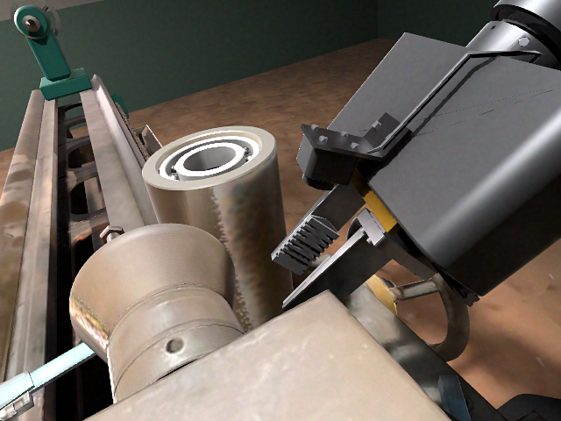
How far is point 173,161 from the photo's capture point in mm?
265

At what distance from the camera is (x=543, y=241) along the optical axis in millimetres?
132

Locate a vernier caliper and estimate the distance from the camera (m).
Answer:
(13,396), 0.285 m

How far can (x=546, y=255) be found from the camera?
4.296 feet

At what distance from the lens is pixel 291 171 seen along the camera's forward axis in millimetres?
2119

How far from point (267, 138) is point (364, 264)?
0.381 ft

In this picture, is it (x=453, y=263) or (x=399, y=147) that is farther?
(x=399, y=147)

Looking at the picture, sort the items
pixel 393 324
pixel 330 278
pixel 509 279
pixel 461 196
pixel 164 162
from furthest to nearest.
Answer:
1. pixel 509 279
2. pixel 393 324
3. pixel 164 162
4. pixel 330 278
5. pixel 461 196

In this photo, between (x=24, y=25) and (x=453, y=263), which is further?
(x=24, y=25)

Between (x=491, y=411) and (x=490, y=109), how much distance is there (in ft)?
0.772

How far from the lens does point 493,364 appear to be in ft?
3.355

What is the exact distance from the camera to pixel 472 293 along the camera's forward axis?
14.2cm

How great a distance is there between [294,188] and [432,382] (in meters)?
1.693

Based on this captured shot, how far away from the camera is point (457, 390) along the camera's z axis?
0.875 ft

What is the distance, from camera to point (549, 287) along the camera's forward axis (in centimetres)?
120.0

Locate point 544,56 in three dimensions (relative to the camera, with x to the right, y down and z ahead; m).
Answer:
(0.108, -0.063, 0.152)

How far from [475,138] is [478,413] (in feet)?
0.747

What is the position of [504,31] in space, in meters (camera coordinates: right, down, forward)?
(0.095, -0.076, 0.157)
